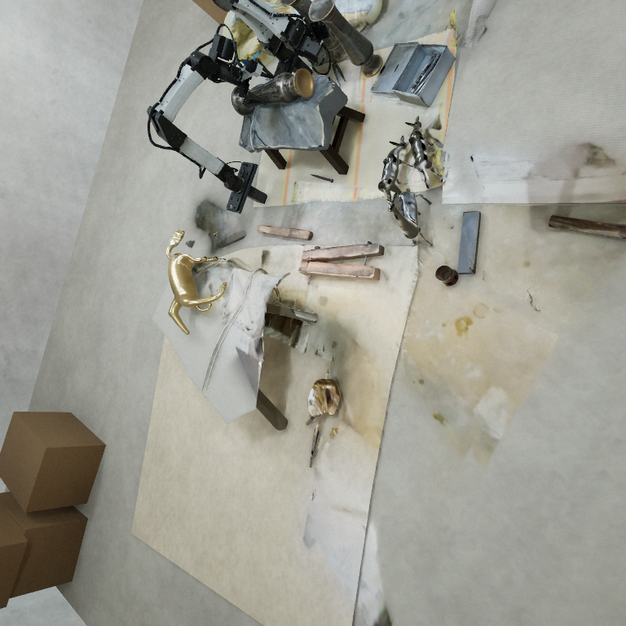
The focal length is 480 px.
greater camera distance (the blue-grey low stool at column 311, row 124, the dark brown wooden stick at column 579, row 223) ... the blue-grey low stool
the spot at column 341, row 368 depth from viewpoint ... 1.67 m
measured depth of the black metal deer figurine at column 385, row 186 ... 1.51 m
